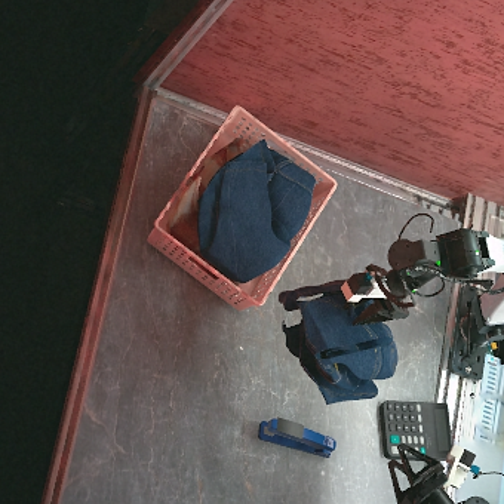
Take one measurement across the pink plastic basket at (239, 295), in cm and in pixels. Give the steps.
True size ~ 26.6 cm
Opposite edges: (188, 173), (297, 248)
Size in the image = sqrt((297 - 188)**2 + (248 - 173)**2) = 132 px
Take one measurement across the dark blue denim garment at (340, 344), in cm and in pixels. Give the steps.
True size ~ 21.8 cm
Opposite edges: (326, 283), (353, 399)
Size in the image = sqrt((353 - 326)**2 + (399 - 283)**2) = 119 px
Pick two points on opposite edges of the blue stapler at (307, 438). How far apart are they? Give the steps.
True size ~ 15.4 cm
Opposite edges: (259, 425), (336, 447)
Size in the image = sqrt((336 - 259)**2 + (447 - 425)**2) = 80 px
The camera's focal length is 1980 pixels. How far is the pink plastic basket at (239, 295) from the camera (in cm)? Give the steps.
Distance = focal length * true size / size in the image = 1980 * 26.6 / 132 = 399.0 cm
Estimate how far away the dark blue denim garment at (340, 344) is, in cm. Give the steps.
Distance = focal length * true size / size in the image = 1980 * 21.8 / 119 = 362.7 cm
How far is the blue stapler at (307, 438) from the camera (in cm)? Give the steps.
Distance = focal length * true size / size in the image = 1980 * 15.4 / 80 = 381.1 cm
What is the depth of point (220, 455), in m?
3.720
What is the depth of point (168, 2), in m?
3.996
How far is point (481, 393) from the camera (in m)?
4.016
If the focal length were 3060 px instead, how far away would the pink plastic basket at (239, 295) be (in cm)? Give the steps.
Distance = focal length * true size / size in the image = 3060 * 26.6 / 132 = 616.6 cm
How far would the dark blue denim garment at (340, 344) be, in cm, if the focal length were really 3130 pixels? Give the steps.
Distance = focal length * true size / size in the image = 3130 * 21.8 / 119 = 573.4 cm
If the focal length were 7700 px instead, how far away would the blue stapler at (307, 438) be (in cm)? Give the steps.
Distance = focal length * true size / size in the image = 7700 * 15.4 / 80 = 1482.2 cm
